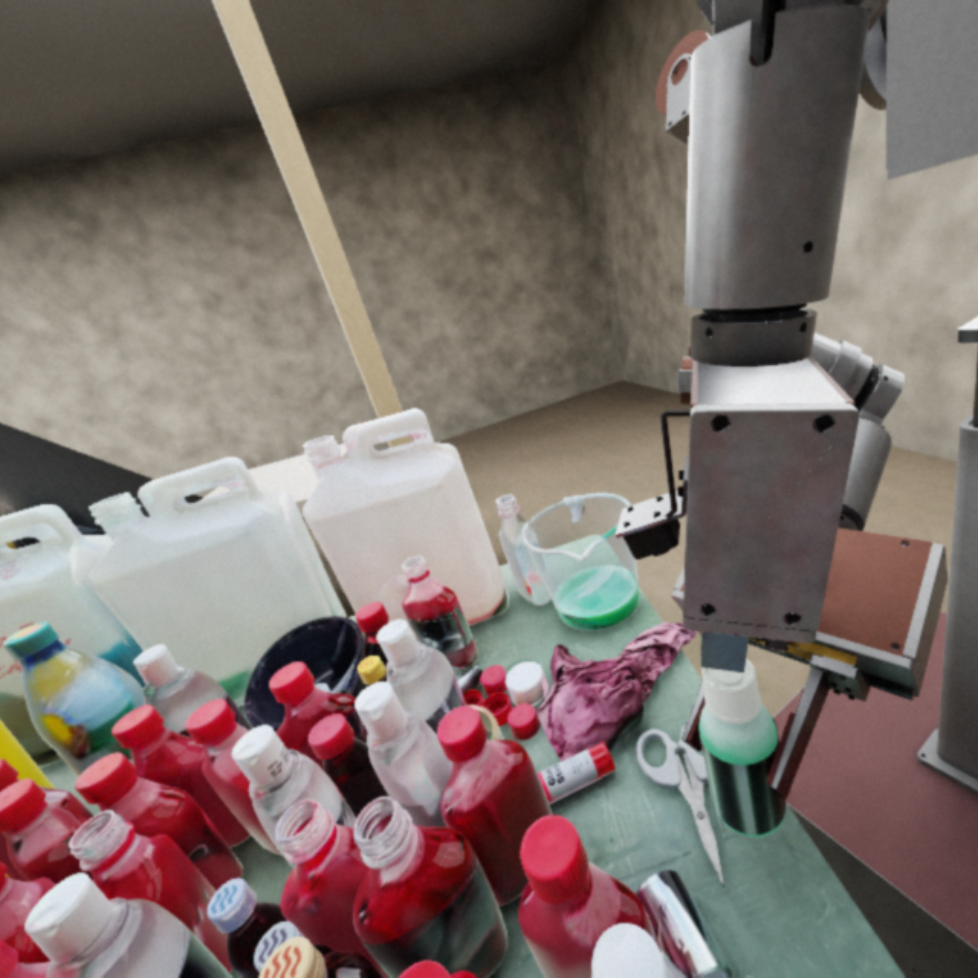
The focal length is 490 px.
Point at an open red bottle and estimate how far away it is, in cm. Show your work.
Location: (417, 900)
Endpoints: (359, 887), (490, 887)
Size in pixels = 490 - 359 = 131 px
True size ~ 8.2 cm
Distance = focal length * true size / size in pixels = 490 * 8.2 / 131 = 30.7 cm
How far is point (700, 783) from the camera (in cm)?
40.5
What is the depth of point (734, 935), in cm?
31.6
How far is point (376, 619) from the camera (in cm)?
52.5
